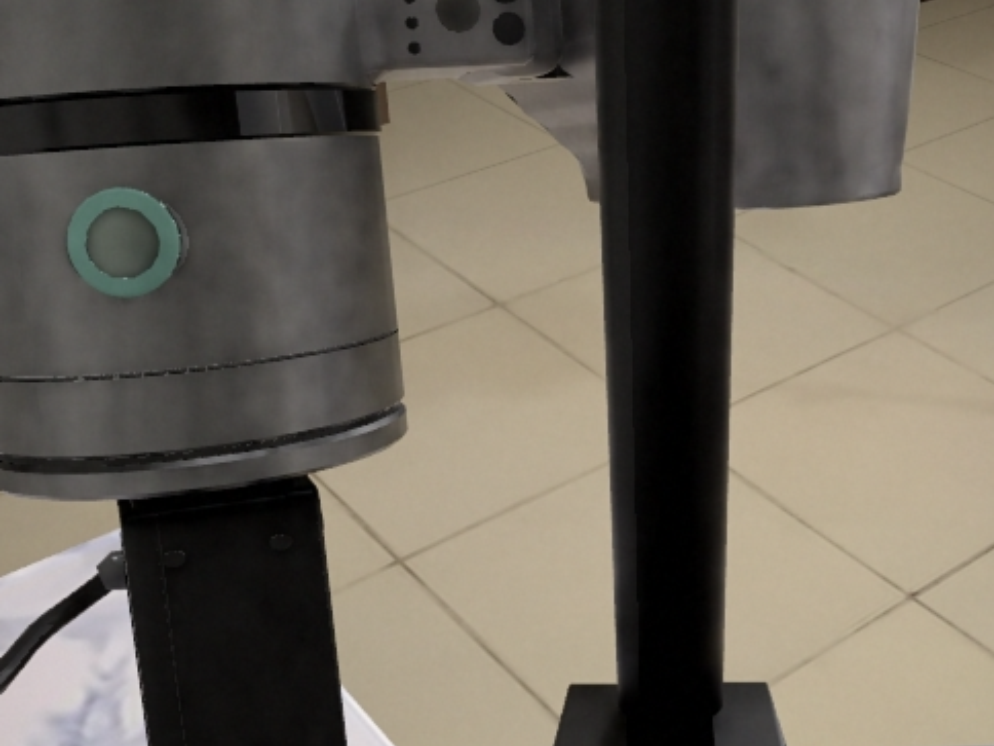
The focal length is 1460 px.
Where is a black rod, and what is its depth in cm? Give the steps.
Location: (662, 633)
Endpoints: (606, 351), (730, 351)
Apparent size = 730 − 606 = 124 px
Real size ≈ 1.2 cm
Distance = focal length × real size ÷ apparent size = 1460 × 1.2 ÷ 124 = 14.1 cm
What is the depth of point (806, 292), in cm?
214.3
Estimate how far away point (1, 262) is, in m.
0.17
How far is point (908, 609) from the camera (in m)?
1.57
